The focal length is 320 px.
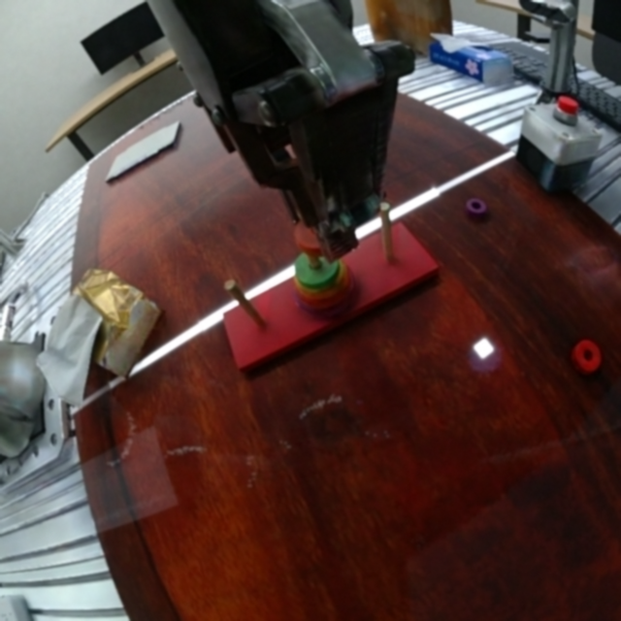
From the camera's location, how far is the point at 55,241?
506 millimetres

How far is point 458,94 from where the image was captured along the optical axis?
388mm

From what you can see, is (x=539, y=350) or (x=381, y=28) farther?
(x=381, y=28)

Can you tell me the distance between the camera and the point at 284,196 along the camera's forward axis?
16.5 cm

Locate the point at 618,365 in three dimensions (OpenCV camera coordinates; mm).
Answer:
(247, 44, 170)

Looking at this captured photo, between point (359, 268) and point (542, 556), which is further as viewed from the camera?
point (359, 268)

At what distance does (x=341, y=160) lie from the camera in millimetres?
84

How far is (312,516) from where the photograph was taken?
189mm

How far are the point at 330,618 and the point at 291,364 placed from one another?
0.654 ft

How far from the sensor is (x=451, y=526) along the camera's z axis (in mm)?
162

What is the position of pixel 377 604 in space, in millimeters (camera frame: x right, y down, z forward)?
(45, 195, 147)

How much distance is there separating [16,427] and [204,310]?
28.3cm

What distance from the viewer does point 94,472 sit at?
24.3 centimetres

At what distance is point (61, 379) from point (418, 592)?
0.337 metres

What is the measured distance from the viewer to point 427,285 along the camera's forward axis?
25.1 cm

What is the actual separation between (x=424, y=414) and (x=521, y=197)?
0.798ft

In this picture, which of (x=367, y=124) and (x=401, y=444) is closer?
(x=367, y=124)
